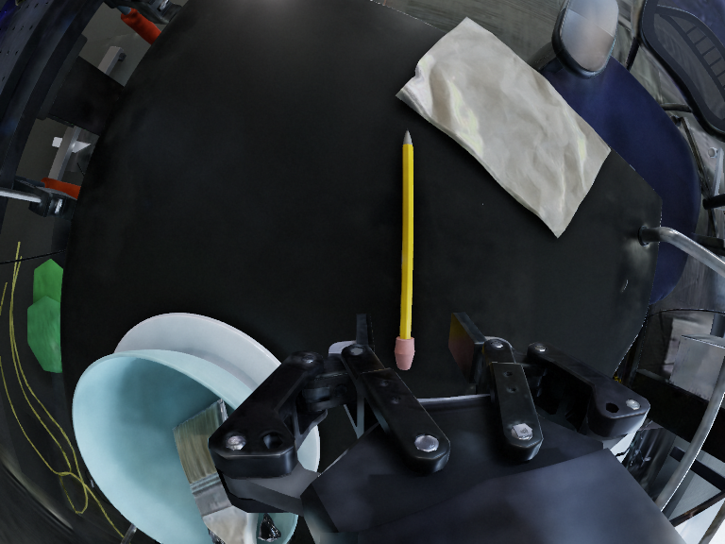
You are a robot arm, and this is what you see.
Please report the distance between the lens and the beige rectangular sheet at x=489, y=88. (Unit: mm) 205mm or so.
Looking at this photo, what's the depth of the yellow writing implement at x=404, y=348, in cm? Roughly 21cm from the viewpoint.
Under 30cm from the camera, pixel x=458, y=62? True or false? true
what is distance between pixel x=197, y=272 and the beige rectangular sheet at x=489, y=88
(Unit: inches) About 10in.
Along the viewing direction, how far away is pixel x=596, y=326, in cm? Somewhere near 22cm.
